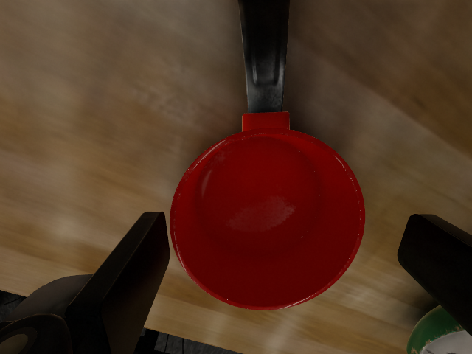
**Question:** So is the red measuring cup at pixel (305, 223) left of the fingers, or right of them?
**Answer:** right

**Question:** Would you say the spot at pixel (10, 74) is left or right of the gripper?
**Answer:** left

**Question:** The spot at pixel (62, 115) — how much sideways and how much up or down to line up in inches? Roughly is fine.
**Answer:** 4 inches left, then 2 inches up

**Question:** Figure out the distance from the fingertips to the spot at pixel (411, 299). In inches, please. Roughly is fine.
**Answer:** around 7 inches

